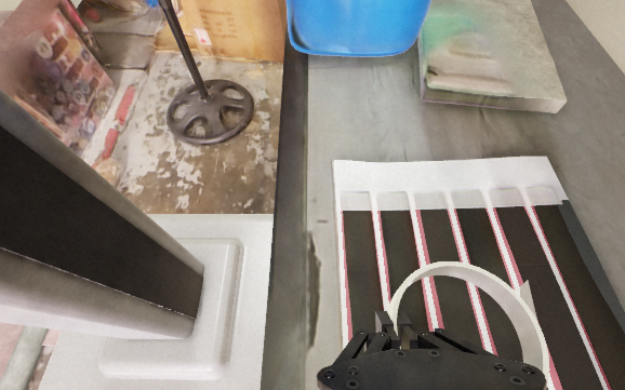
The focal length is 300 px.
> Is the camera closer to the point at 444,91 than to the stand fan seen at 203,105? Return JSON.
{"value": true}
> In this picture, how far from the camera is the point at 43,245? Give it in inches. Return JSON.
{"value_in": 12}
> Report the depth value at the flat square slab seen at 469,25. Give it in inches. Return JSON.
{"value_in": 15}
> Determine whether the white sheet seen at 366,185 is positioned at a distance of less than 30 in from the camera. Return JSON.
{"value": true}
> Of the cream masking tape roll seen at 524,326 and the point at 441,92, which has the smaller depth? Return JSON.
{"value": "cream masking tape roll seen at 524,326"}
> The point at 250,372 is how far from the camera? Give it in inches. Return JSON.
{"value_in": 26}
